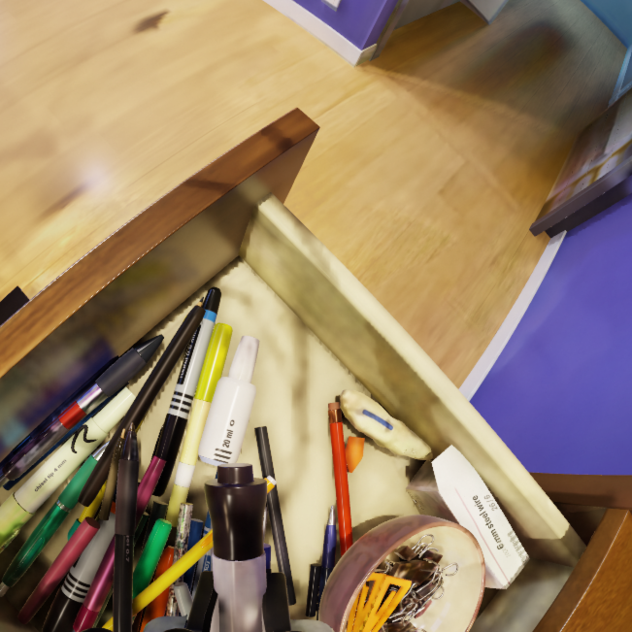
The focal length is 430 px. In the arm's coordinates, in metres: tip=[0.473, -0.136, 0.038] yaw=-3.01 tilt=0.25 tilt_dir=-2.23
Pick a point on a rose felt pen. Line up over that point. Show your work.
Rose felt pen: at (84, 538)
Spot straight below the gripper: (241, 591)
Gap right in the picture ≈ -0.075 m
Gap up in the picture ≈ -0.009 m (as if seen from straight overhead; perspective puts the point's pixel above the landing spot)
Picture right, in the arm's axes = (cos(yaw), sin(yaw)) = (cos(-3.01), sin(-3.01)) = (-0.991, -0.131)
Picture up, in the arm's axes = (-sin(yaw), cos(yaw)) = (0.131, -0.991)
Move = gap right × picture right + gap up × picture up = -0.075 × (-0.991, -0.131) + (-0.009) × (0.131, -0.991) = (0.073, 0.019) m
New position = tip + move = (0.473, -0.136) + (0.073, 0.019) = (0.546, -0.117) m
Distance to move = √(0.073² + 0.019²) = 0.075 m
Already lined up (within 0.02 m)? 0.075 ≥ 0.02, so no
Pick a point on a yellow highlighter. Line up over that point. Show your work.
Yellow highlighter: at (204, 395)
Spot straight below the gripper: (241, 591)
Gap right in the picture ≈ -0.007 m
Gap up in the picture ≈ 0.078 m
Picture right, in the arm's axes = (cos(yaw), sin(yaw)) = (cos(-3.01), sin(-3.01)) = (-0.991, -0.131)
Picture up, in the arm's axes = (-sin(yaw), cos(yaw)) = (0.131, -0.991)
Move = gap right × picture right + gap up × picture up = -0.007 × (-0.991, -0.131) + 0.078 × (0.131, -0.991) = (0.017, -0.076) m
New position = tip + move = (0.473, -0.136) + (0.017, -0.076) = (0.490, -0.212) m
Distance to move = √(0.017² + (-0.076)²) = 0.078 m
Already lined up (within 0.02 m)? 0.078 ≥ 0.02, so no
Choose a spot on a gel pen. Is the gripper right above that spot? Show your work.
Gel pen: at (120, 595)
Spot straight below the gripper: (241, 591)
Gap right in the picture ≈ -0.053 m
Gap up in the picture ≈ -0.037 m
Picture right, in the arm's axes = (cos(yaw), sin(yaw)) = (cos(-3.01), sin(-3.01)) = (-0.991, -0.131)
Picture up, in the arm's axes = (-sin(yaw), cos(yaw)) = (0.131, -0.991)
Move = gap right × picture right + gap up × picture up = -0.053 × (-0.991, -0.131) + (-0.037) × (0.131, -0.991) = (0.048, 0.044) m
New position = tip + move = (0.473, -0.136) + (0.048, 0.044) = (0.521, -0.092) m
Distance to move = √(0.048² + 0.044²) = 0.065 m
Lined up (within 0.02 m)? 0.065 ≥ 0.02, so no
